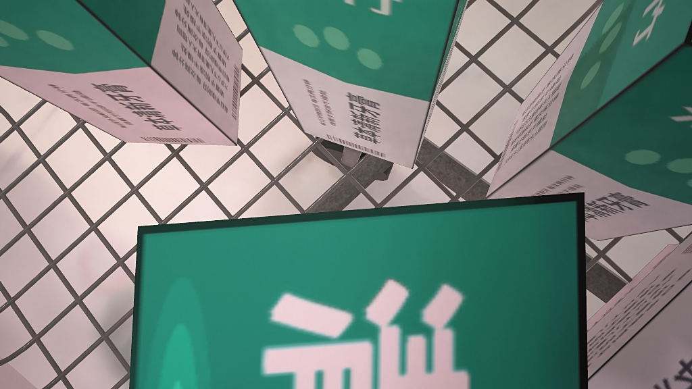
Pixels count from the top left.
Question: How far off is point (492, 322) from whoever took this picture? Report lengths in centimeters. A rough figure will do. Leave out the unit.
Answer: 7

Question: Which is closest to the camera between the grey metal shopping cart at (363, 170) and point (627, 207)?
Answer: point (627, 207)

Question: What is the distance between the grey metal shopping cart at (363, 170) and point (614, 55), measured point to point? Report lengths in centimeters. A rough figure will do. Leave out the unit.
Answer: 51

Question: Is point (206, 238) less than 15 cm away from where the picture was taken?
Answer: Yes

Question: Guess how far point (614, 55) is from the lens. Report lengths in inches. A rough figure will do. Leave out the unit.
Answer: 6

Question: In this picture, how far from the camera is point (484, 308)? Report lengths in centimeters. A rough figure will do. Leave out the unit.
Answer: 7

